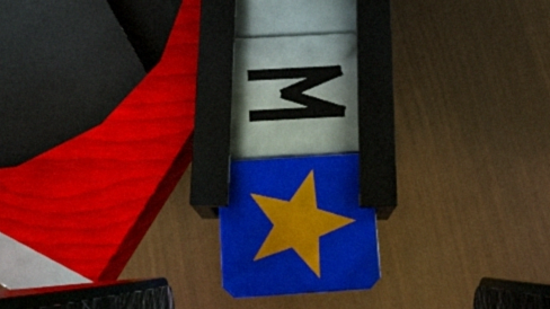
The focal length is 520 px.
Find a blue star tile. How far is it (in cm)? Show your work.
Pixel: (263, 226)
Opposite edges: (219, 230), (376, 220)
Apparent size = sqrt((376 - 219)**2 + (230 - 220)**2) = 157 px
Real size ~ 3.4 cm
Depth = focal length * real size / apparent size = 520 * 3.4 / 157 = 11.3 cm
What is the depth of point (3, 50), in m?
0.134
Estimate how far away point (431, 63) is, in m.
0.257
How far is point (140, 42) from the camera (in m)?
0.147
